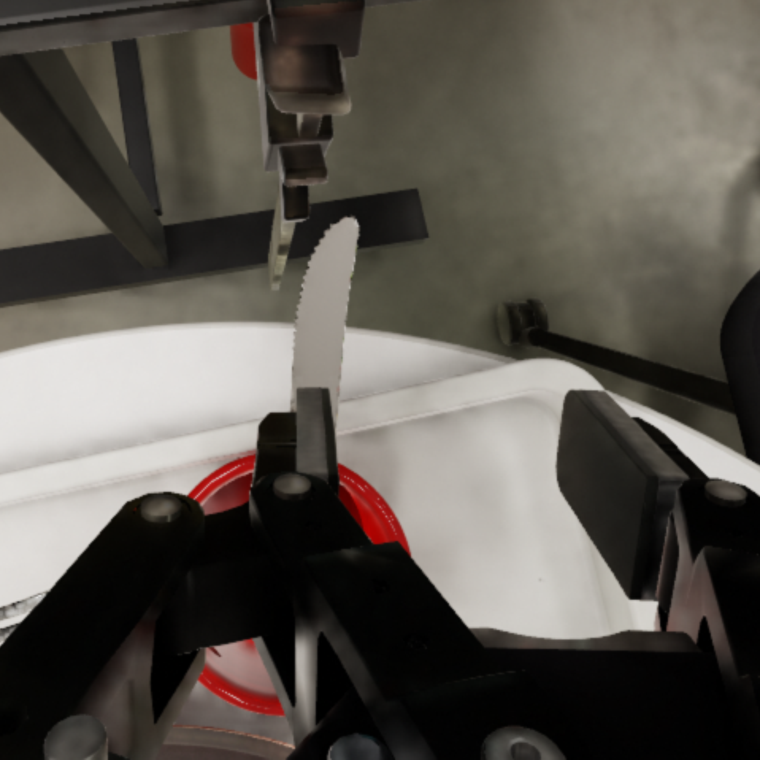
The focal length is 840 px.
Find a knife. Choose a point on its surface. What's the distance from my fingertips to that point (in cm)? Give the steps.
Where the fingertips would meet: at (439, 431), depth ≈ 16.8 cm
Knife: at (338, 262), depth ≈ 24.3 cm
Forward = object depth - fingertip depth = 24.3 - 16.8 = 7.5 cm
Right of the fingertips ≈ -1.3 cm
Down from the fingertips ≈ -3.7 cm
Total distance = √(forward² + right² + down²) = √(7.5² + (-1.3)² + (-3.7)²) = 8.5 cm
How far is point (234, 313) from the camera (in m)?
1.121
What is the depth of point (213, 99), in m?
1.149
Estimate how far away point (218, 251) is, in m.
1.019
